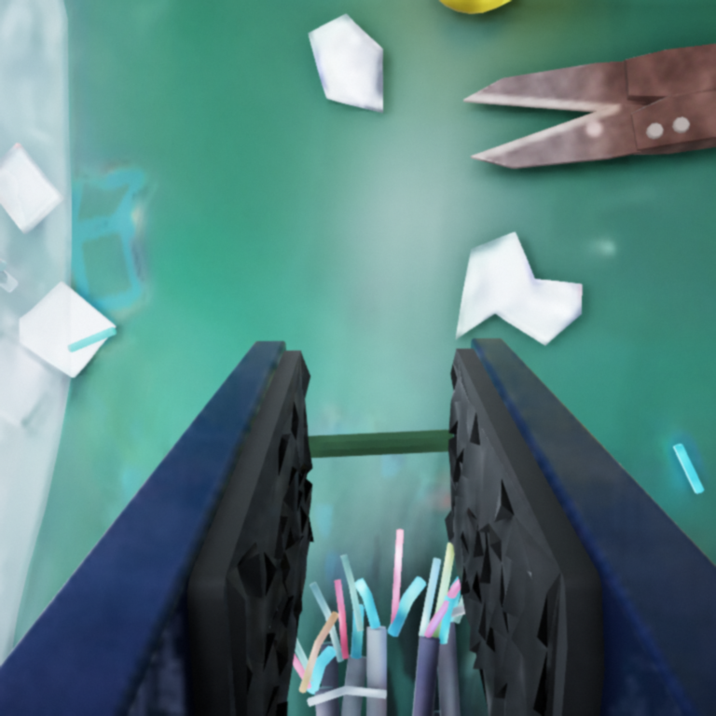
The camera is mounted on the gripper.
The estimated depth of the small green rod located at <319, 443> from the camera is 0.089 meters.
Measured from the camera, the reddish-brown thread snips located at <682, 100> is 0.155 meters away.
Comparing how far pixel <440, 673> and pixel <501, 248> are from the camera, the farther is pixel <501, 248>.
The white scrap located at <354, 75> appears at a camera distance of 0.167 meters.
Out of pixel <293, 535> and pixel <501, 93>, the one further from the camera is pixel <501, 93>.
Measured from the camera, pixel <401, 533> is 0.139 meters away.
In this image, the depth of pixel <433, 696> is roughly 0.135 meters.
